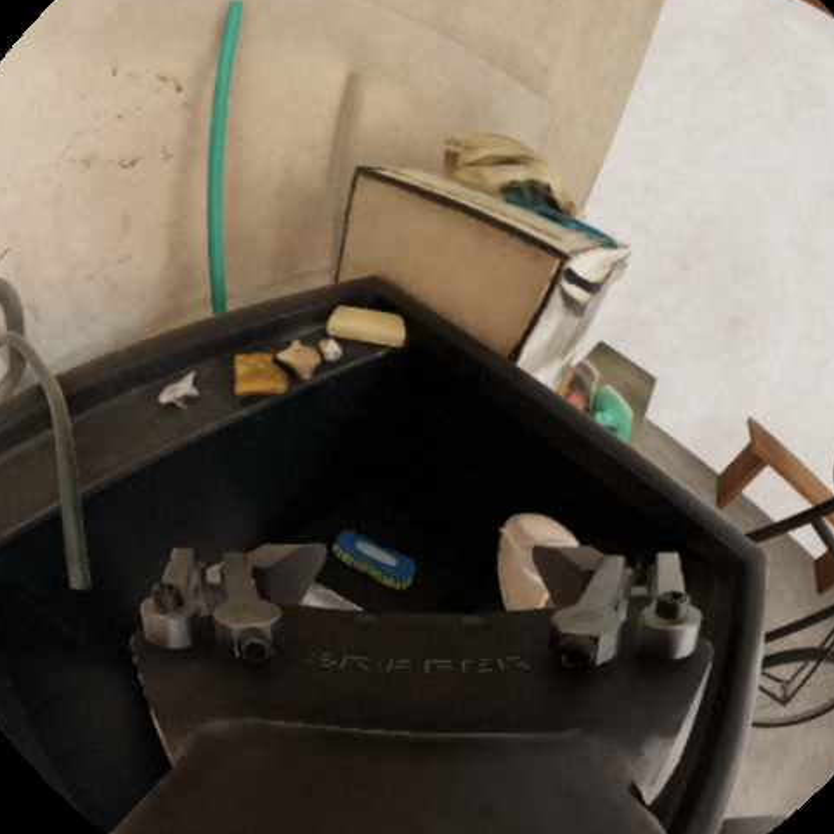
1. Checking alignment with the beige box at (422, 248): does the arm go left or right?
Pretty sure it's left.
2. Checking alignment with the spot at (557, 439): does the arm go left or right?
Pretty sure it's right.
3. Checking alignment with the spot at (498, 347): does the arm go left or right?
Pretty sure it's right.
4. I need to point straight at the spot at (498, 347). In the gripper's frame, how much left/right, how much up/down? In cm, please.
The sideways and vertical offset from the gripper's axis to the spot at (498, 347) is 7.4cm right and 16.0cm up.
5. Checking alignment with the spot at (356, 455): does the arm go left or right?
Pretty sure it's left.
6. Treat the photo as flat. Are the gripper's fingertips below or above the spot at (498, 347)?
In the photo, the gripper's fingertips are below the spot at (498, 347).
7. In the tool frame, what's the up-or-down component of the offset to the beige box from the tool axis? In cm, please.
Go 28.4cm up.
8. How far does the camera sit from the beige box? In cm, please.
Roughly 43.8cm from the viewpoint.
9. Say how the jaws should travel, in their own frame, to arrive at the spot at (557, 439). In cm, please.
The gripper should go 12.7cm right, 5.3cm up and 21.5cm forward.
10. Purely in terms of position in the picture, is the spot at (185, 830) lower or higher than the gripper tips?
The spot at (185, 830) is lower in the picture.
